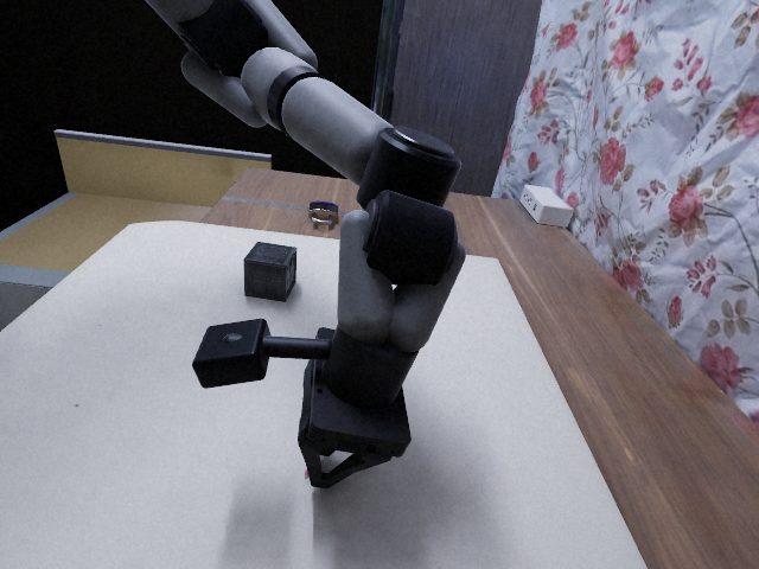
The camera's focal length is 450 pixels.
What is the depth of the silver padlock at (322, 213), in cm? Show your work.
Real span ~ 5.2 cm
Endpoints: (308, 211), (336, 215)
Span in the image = sqrt((336 - 308)**2 + (215 - 211)**2) = 28 px
Distance = focal length * real span / span in the image = 450 * 5.2 / 28 = 83.6 cm
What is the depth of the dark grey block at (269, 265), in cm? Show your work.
Real span ~ 7.3 cm
Endpoints: (265, 298), (273, 244)
Span in the image = sqrt((273 - 265)**2 + (298 - 244)**2) = 55 px
Distance = focal length * real span / span in the image = 450 * 7.3 / 55 = 59.7 cm
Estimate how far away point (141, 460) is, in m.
0.354
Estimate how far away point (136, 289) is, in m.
0.552
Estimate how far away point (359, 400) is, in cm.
28.7
